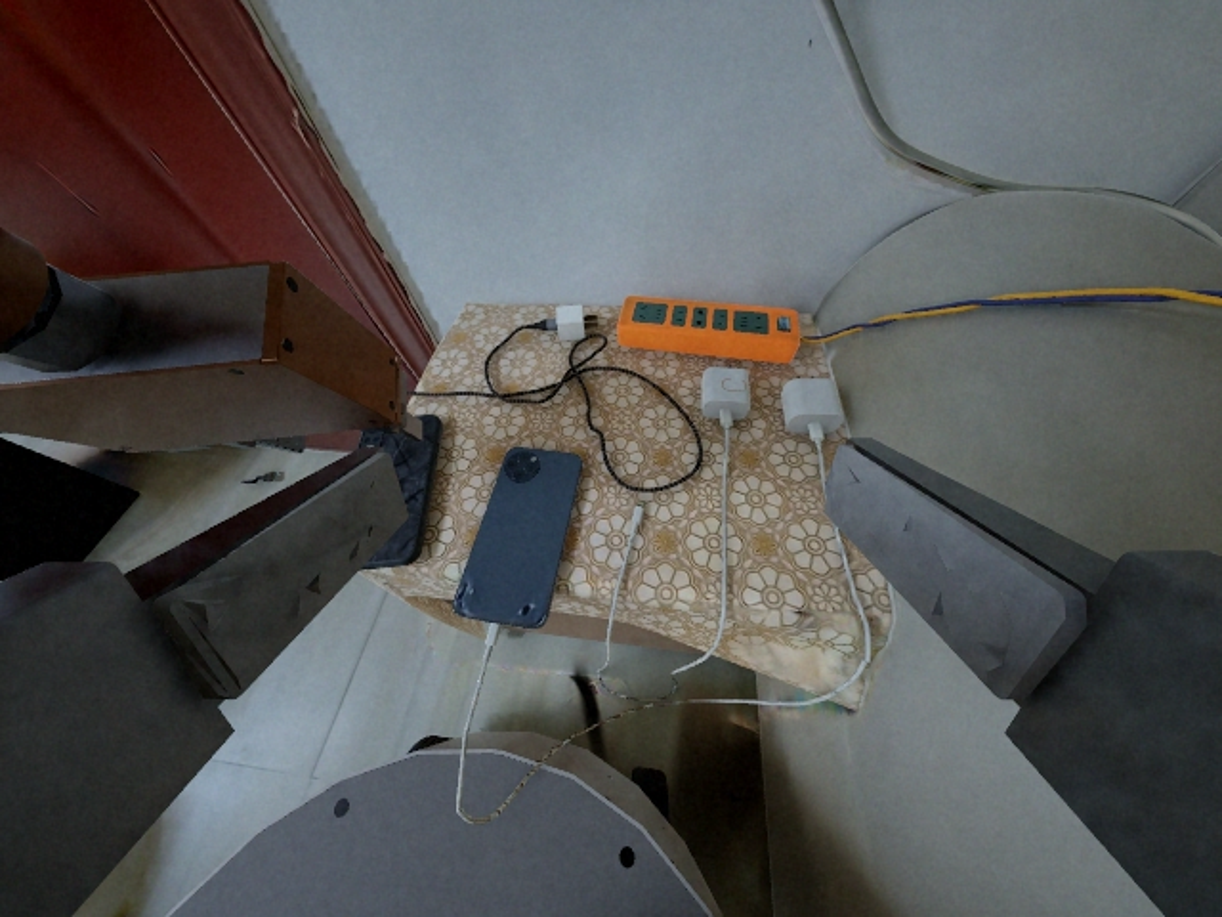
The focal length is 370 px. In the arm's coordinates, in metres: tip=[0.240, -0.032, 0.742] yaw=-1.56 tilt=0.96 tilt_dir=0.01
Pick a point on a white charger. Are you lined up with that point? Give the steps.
White charger: pixel (810, 404)
Spot straight below the gripper: (624, 660)
Offset right in the image ≈ 0.167 m
Offset up in the image ≈ 0.174 m
Image right, in the arm's axes = (cos(yaw), sin(yaw)) = (cos(-1.56), sin(-1.56)) = (0.011, -1.000)
Image up, in the arm's axes = (-sin(yaw), cos(yaw)) = (1.000, 0.011)
Move = offset right × image right + offset up × image up = 0.167 × (0.011, -1.000) + 0.174 × (1.000, 0.011) = (0.176, -0.165) m
New position = tip + move = (0.240, -0.032) + (0.176, -0.165) = (0.416, -0.197) m
Distance to move = √(0.176² + (-0.165)²) = 0.241 m
Lined up (within 0.02 m)? 0.241 ≥ 0.02, so no
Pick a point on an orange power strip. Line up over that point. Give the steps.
Orange power strip: pixel (737, 323)
Spot straight below the gripper: (624, 660)
Offset right in the image ≈ 0.125 m
Offset up in the image ≈ 0.287 m
Image right, in the arm's axes = (cos(yaw), sin(yaw)) = (cos(-1.56), sin(-1.56)) = (0.011, -1.000)
Image up, in the arm's axes = (-sin(yaw), cos(yaw)) = (1.000, 0.011)
Move = offset right × image right + offset up × image up = 0.125 × (0.011, -1.000) + 0.287 × (1.000, 0.011) = (0.288, -0.122) m
New position = tip + move = (0.240, -0.032) + (0.288, -0.122) = (0.528, -0.154) m
Distance to move = √(0.288² + (-0.122)²) = 0.313 m
Lined up before the move (within 0.02 m)? 0.313 ≥ 0.02, so no
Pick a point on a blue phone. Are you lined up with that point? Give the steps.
Blue phone: pixel (505, 572)
Spot straight below the gripper: (624, 660)
Offset right in the image ≈ -0.088 m
Offset up in the image ≈ 0.037 m
Image right, in the arm's axes = (cos(yaw), sin(yaw)) = (cos(-1.56), sin(-1.56)) = (0.011, -1.000)
Image up, in the arm's axes = (-sin(yaw), cos(yaw)) = (1.000, 0.011)
Move = offset right × image right + offset up × image up = -0.088 × (0.011, -1.000) + 0.037 × (1.000, 0.011) = (0.036, 0.088) m
New position = tip + move = (0.240, -0.032) + (0.036, 0.088) = (0.276, 0.056) m
Distance to move = √(0.036² + 0.088²) = 0.095 m
Lined up (within 0.02 m)? 0.095 ≥ 0.02, so no
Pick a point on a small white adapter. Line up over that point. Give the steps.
Small white adapter: pixel (568, 329)
Spot straight below the gripper: (624, 660)
Offset right in the image ≈ -0.056 m
Offset up in the image ≈ 0.297 m
Image right, in the arm's axes = (cos(yaw), sin(yaw)) = (cos(-1.56), sin(-1.56)) = (0.011, -1.000)
Image up, in the arm's axes = (-sin(yaw), cos(yaw)) = (1.000, 0.011)
Move = offset right × image right + offset up × image up = -0.056 × (0.011, -1.000) + 0.297 × (1.000, 0.011) = (0.296, 0.059) m
New position = tip + move = (0.240, -0.032) + (0.296, 0.059) = (0.536, 0.027) m
Distance to move = √(0.296² + 0.059²) = 0.302 m
Lined up before the move (within 0.02 m)? 0.302 ≥ 0.02, so no
